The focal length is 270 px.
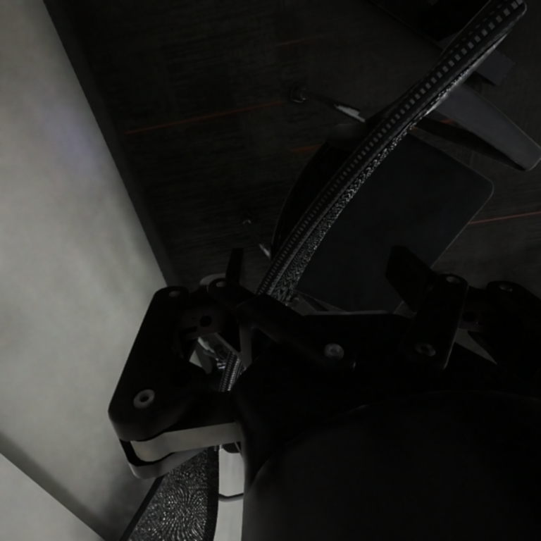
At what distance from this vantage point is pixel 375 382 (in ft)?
0.24

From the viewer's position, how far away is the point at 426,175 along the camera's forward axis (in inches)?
24.03

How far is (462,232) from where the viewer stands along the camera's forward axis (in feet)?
3.92

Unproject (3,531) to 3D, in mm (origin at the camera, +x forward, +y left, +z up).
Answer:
(429, 429, -419)

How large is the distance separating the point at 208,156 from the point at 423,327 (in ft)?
3.61

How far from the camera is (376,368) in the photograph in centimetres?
7.7

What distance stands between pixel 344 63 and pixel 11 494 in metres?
1.35

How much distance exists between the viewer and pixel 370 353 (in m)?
0.08

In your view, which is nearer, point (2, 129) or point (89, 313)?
point (2, 129)

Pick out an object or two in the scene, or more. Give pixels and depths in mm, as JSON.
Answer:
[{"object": "black chair", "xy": [212, 504], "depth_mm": 949}]

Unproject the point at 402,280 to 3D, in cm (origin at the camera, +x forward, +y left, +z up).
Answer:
(14.4, -7.1, -0.5)

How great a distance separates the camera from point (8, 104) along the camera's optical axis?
23.28 inches

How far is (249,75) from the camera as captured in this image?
0.92 m

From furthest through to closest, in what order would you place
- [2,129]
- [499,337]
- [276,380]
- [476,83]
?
[476,83]
[2,129]
[499,337]
[276,380]

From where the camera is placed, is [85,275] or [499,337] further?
[85,275]

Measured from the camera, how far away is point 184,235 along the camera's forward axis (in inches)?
46.91

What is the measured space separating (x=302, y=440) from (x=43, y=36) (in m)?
1.13

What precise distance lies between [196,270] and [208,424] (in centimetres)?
125.4
